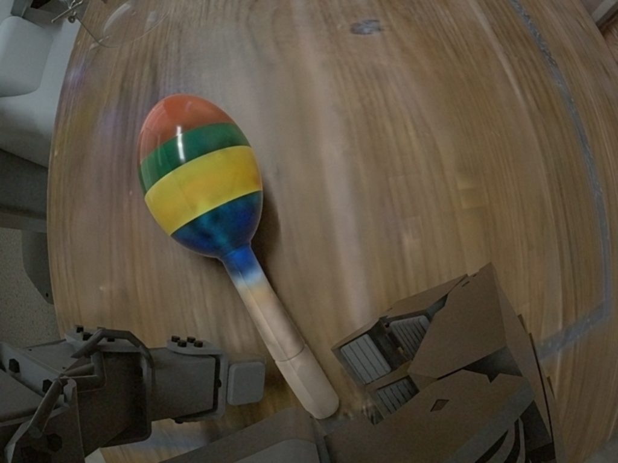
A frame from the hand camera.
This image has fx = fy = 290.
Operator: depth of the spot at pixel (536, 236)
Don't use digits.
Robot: One hundred sixty-nine millimetres.
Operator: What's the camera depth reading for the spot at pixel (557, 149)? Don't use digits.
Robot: One hundred seventy-seven millimetres.
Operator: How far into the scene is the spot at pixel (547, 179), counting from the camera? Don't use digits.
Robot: One hundred seventy-three millimetres.
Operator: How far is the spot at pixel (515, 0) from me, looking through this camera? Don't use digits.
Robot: One hundred ninety-five millimetres.
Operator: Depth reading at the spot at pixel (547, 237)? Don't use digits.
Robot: One hundred sixty-nine millimetres.
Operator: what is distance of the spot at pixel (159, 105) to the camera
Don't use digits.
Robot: One hundred ten millimetres.
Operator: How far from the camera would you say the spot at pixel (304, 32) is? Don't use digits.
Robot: One hundred seventy-two millimetres.
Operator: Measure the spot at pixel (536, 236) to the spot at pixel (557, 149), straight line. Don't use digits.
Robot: Eighty-eight millimetres.
